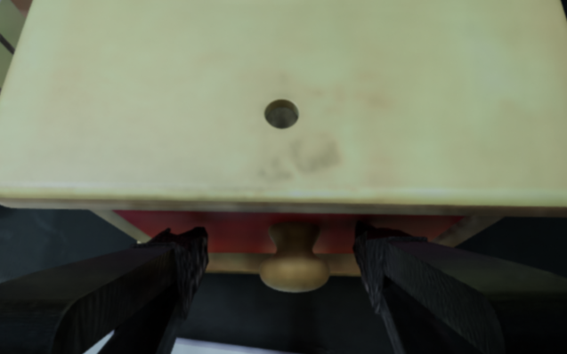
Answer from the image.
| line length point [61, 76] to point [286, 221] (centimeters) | 7.8 |
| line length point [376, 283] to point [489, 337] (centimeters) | 5.3 |
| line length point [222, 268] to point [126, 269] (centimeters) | 10.3 |
